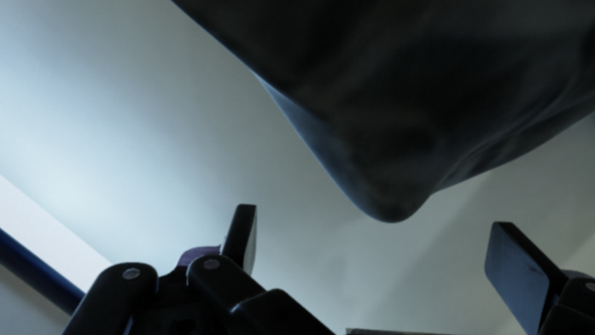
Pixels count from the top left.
So how far away from us is point (307, 171) in this picture (centimeters)? Return JSON.
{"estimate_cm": 26.4}

can u tell if point (307, 171) is left or right of gripper
Return JSON.
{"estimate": "left"}

Which is more near to the fingers, point (205, 234) or point (300, 170)? Return JSON.
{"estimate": "point (300, 170)"}

